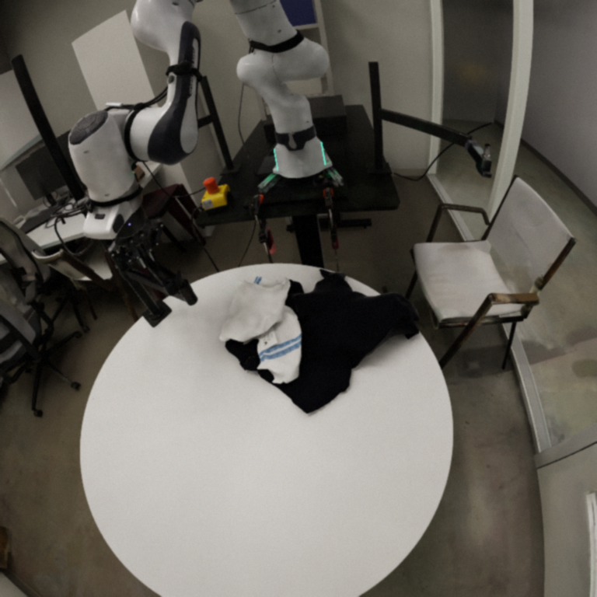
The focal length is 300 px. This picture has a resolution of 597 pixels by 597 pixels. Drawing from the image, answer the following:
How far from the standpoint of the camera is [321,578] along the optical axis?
0.359m

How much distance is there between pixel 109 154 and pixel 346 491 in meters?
0.672

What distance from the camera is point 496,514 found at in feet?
2.672

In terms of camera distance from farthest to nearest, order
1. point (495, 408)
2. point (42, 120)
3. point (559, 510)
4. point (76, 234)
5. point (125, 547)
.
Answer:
1. point (76, 234)
2. point (495, 408)
3. point (559, 510)
4. point (125, 547)
5. point (42, 120)

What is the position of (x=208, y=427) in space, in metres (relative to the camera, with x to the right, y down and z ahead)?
(-0.191, 0.273, 0.584)

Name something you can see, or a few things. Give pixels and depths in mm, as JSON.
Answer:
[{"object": "yellow emergency stop box", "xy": [215, 201], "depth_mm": 830}, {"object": "black cloth", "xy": [334, 336], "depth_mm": 611}, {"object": "black stand", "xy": [49, 139], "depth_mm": 396}, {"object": "white cloth", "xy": [256, 305], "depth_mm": 684}, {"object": "desk chair", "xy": [16, 336], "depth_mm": 1186}]

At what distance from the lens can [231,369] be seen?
2.201 ft

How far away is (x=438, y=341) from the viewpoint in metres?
1.396

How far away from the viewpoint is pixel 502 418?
1.074 m

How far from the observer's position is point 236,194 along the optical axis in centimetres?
93.1

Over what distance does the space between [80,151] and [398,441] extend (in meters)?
0.714

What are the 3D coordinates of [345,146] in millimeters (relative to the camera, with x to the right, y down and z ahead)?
(183, -592, 1068)

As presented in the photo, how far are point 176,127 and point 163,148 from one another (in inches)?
1.43

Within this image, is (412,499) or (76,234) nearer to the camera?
(412,499)

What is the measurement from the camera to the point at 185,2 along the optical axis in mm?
308

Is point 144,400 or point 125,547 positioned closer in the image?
point 125,547

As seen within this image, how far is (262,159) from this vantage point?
3.608 feet

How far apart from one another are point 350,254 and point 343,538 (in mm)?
1661
